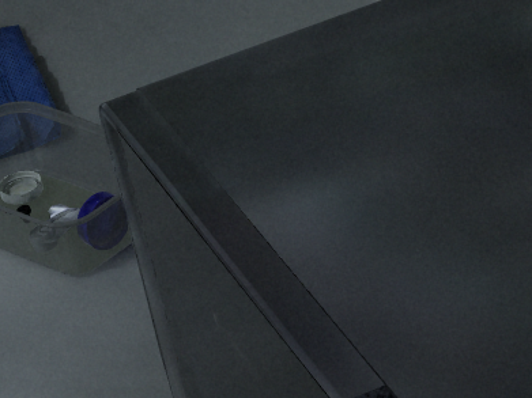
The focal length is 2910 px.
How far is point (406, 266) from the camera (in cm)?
150.4
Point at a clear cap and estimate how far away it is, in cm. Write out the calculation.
Location: (23, 181)
Opposite edges: (0, 194), (42, 180)
Size in pixels = sqrt((42 - 0)^2 + (194 - 180)^2) = 44 px
True size: about 3.2 cm
Depth = focal length * true size / size in pixels = 2910 * 3.2 / 44 = 211.6 cm
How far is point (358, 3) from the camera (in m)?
2.255
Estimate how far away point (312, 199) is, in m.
1.570
